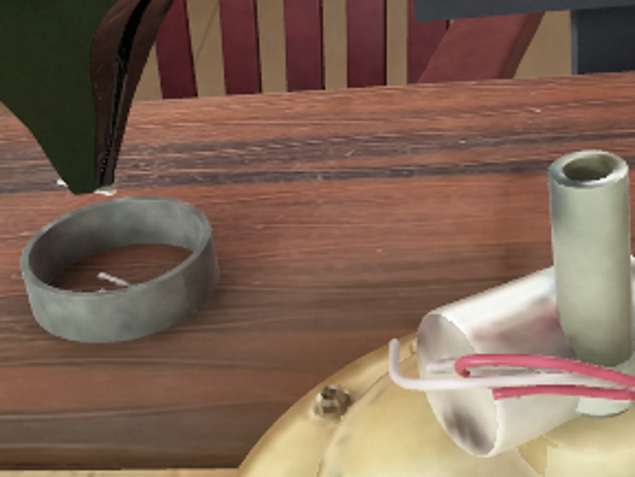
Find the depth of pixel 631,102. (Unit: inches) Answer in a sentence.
Pixel 631,102 has a depth from the camera of 22.6 in.
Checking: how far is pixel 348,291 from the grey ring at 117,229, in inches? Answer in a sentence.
The distance of pixel 348,291 from the grey ring at 117,229 is about 4.0 in.
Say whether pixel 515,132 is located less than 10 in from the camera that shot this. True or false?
False
